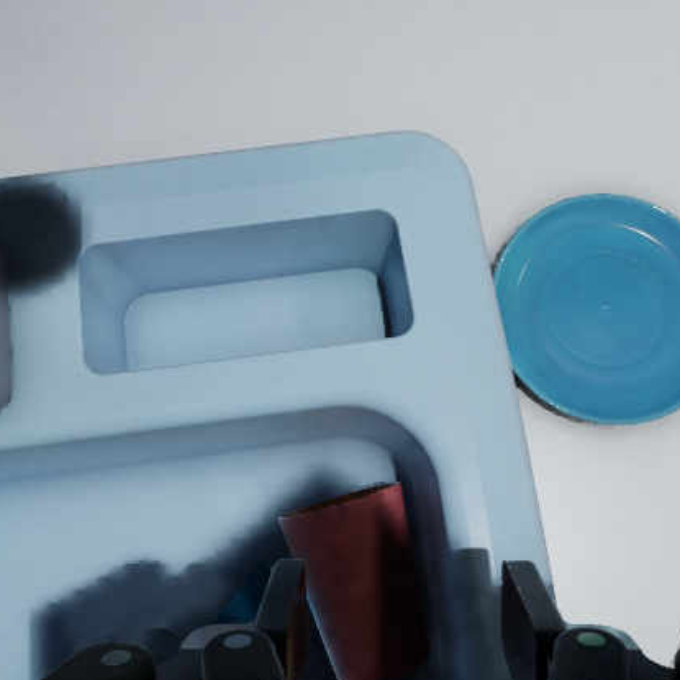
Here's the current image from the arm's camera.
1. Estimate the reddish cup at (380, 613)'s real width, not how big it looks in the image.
About 3.4cm.
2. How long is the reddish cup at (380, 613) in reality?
Maybe 6.3cm.
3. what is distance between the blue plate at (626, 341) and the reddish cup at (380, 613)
About 16.0cm, straight-line.
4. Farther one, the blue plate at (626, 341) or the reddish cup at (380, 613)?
That's the blue plate.
